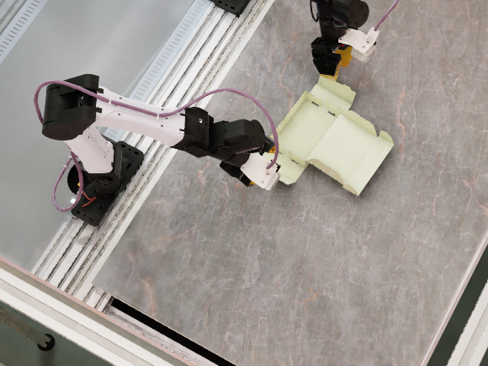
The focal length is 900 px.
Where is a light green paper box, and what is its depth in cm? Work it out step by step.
Pixel: (352, 156)
Opposite edges: (287, 114), (373, 174)
Size in the image = √((373 − 287)² + (174 − 114)²) = 105 px
Physical size ≈ 24.8 cm
Depth = focal length × physical size / size in the image = 900 × 24.8 / 105 = 212.6 cm
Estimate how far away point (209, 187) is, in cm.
202.4
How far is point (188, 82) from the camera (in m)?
2.126
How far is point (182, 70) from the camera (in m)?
2.138
